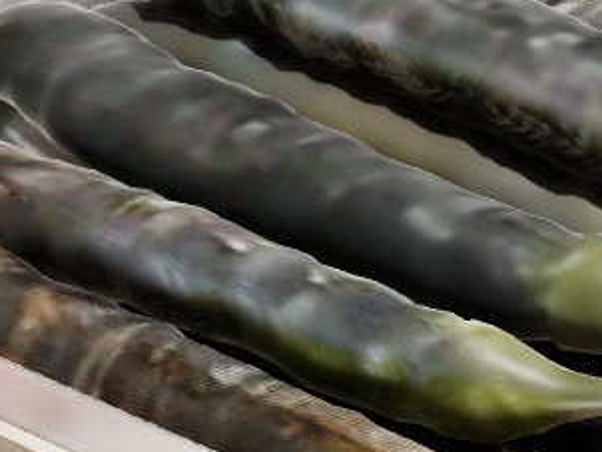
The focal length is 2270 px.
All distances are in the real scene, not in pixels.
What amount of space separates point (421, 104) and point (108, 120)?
75mm

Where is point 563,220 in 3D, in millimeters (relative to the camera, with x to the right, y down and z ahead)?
(59, -1, 507)

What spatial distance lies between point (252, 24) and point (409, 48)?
2.24 inches

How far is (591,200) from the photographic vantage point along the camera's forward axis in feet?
1.663

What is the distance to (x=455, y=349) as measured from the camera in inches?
18.00

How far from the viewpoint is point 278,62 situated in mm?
565

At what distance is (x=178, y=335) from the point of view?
0.495 metres

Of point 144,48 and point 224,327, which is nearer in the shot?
point 224,327

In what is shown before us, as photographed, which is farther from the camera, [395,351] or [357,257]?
[357,257]

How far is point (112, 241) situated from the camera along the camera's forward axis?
507 mm

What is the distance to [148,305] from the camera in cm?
50.4

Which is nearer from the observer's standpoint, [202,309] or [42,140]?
[202,309]

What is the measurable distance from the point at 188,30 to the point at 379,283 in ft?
0.421

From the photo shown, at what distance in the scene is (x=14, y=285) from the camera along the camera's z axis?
20.30 inches

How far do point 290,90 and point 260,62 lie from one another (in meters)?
0.015

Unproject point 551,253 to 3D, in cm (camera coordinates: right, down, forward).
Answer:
(5.3, 0.6, 48.5)

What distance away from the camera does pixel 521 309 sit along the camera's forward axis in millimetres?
486
